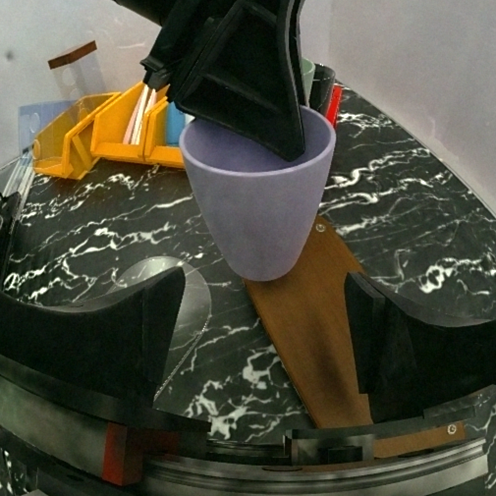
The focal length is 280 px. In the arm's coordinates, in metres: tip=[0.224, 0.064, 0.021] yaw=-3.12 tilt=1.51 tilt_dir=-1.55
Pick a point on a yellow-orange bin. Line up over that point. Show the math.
Yellow-orange bin: pixel (157, 145)
Where the gripper would land: (270, 321)
Offset right in the image ≈ -0.170 m
Offset up in the image ≈ 0.233 m
Image right, in the arm's axes = (cos(yaw), sin(yaw)) = (cos(-3.12), sin(-3.12)) = (-1.000, -0.022)
Image up, in the arm's axes = (-sin(yaw), cos(yaw)) = (0.022, -1.000)
Move = offset right × image right + offset up × image up = -0.170 × (-1.000, -0.022) + 0.233 × (0.022, -1.000) = (0.175, -0.229) m
New position = tip + move = (0.224, 0.064) + (0.175, -0.229) = (0.399, -0.165) m
Length of the move = √(0.175² + (-0.229)²) = 0.288 m
Lined up before the move (within 0.02 m)? 0.288 ≥ 0.02, so no
